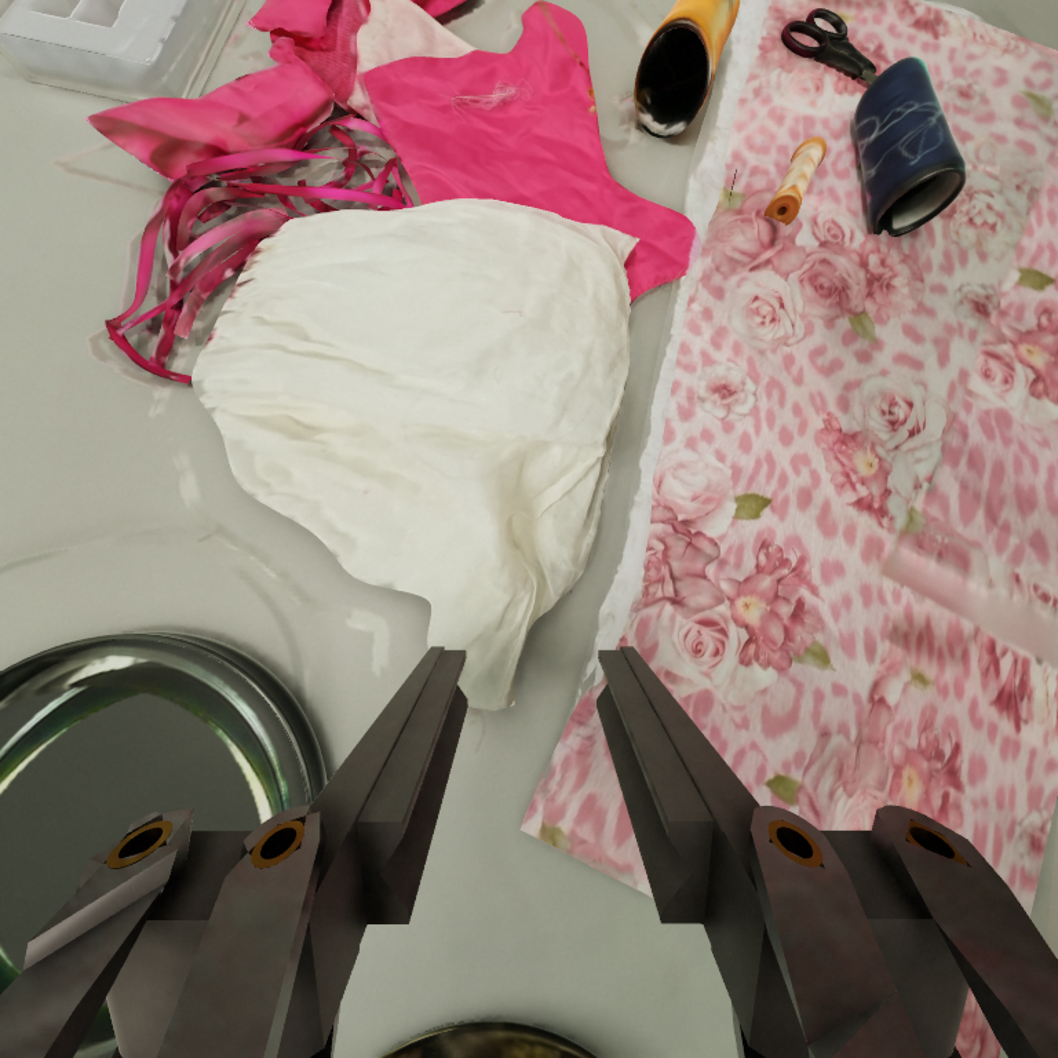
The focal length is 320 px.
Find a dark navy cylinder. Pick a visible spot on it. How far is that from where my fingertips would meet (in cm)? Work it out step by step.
Where the fingertips would meet: at (532, 677), depth ≈ 11.1 cm
Dark navy cylinder: at (904, 106), depth ≈ 20.6 cm
Forward = object depth - fingertip depth = 20.6 - 11.1 = 9.5 cm
Right of the fingertips ≈ 23.9 cm
Down from the fingertips ≈ -32.1 cm
Distance = √(forward² + right² + down²) = √(9.5² + 23.9² + (-32.1)²) = 41.1 cm
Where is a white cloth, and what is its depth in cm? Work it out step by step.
Position in the image: (369, 418)
Edges: (191, 379), (606, 483)
Apparent span = √((606 - 191)² + (483 - 379)²) = 428 px
Physical span ≈ 21.5 cm
Depth = focal length · physical span / apparent span = 320 · 21.5 / 428 = 16.1 cm
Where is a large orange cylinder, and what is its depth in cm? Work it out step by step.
Position in the image: (693, 24)
Edges: (645, 49), (713, 74)
Apparent span = √((713 - 645)² + (74 - 49)²) = 72 px
Physical span ≈ 4.6 cm
Depth = focal length · physical span / apparent span = 320 · 4.6 / 72 = 20.4 cm
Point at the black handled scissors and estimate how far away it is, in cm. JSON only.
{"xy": [836, 55], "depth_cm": 24.3}
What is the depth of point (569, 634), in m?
0.18
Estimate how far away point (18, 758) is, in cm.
15.5
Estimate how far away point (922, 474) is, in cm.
19.9
